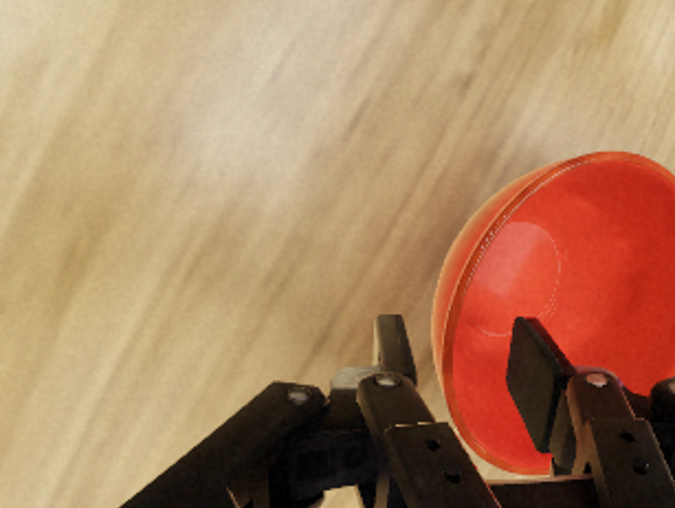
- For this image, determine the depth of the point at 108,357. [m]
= 0.198
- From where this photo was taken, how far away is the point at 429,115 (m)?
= 0.208
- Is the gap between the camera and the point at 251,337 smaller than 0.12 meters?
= No
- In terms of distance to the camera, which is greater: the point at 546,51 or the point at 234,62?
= point at 546,51
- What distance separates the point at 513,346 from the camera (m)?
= 0.170
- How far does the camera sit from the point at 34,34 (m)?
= 0.165
